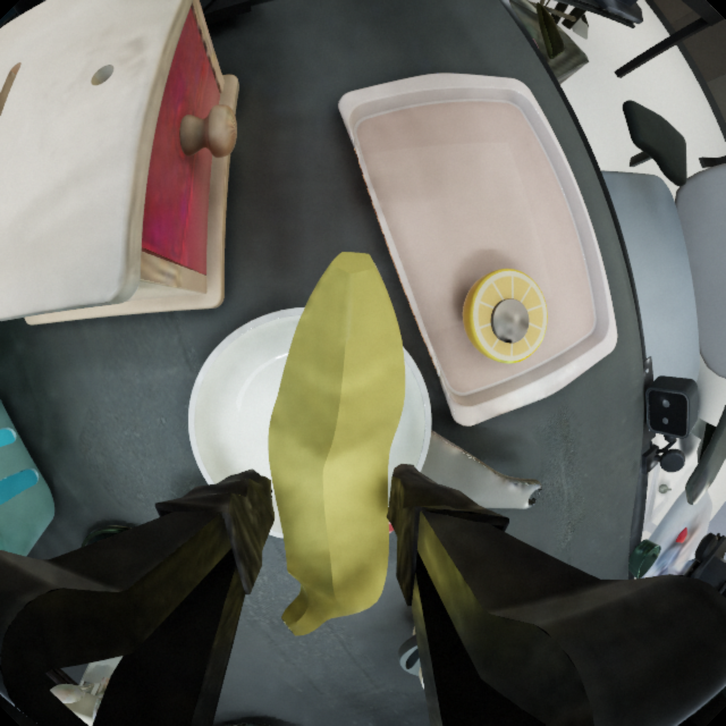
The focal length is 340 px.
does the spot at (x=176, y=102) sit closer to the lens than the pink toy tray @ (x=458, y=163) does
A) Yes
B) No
A
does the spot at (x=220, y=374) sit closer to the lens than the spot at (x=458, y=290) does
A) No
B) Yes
B
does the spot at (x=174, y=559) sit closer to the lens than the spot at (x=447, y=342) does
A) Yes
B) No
A
